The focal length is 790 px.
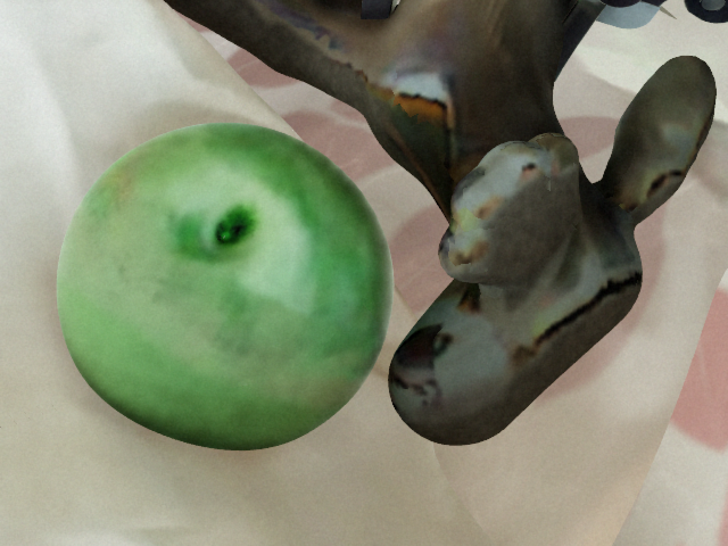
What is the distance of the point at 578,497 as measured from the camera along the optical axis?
22.2cm

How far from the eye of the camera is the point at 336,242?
168 mm

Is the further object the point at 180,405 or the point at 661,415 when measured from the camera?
the point at 661,415

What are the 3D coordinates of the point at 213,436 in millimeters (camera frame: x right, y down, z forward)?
(-33, 35, 170)

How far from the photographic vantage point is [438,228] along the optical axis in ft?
0.804

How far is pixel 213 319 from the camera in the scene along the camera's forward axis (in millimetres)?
157

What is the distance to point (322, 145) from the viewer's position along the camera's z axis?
24.9 cm

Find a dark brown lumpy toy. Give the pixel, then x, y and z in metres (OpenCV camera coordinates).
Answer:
(518, 182), at (0.031, -0.018, 0.159)

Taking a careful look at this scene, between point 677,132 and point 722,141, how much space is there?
4.13 inches

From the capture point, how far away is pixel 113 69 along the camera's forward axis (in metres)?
0.193

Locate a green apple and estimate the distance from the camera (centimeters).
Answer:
(226, 272), 16.0 centimeters

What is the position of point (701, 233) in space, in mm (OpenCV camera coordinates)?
(110, -13, 258)

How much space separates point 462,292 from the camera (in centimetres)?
18.3

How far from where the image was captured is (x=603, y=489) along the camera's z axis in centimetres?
22.4

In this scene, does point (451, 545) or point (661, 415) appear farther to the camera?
point (661, 415)

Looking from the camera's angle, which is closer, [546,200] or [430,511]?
[546,200]

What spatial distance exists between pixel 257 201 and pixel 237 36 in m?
0.081

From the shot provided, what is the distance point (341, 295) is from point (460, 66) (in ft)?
0.210

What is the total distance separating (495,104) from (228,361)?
8.8cm
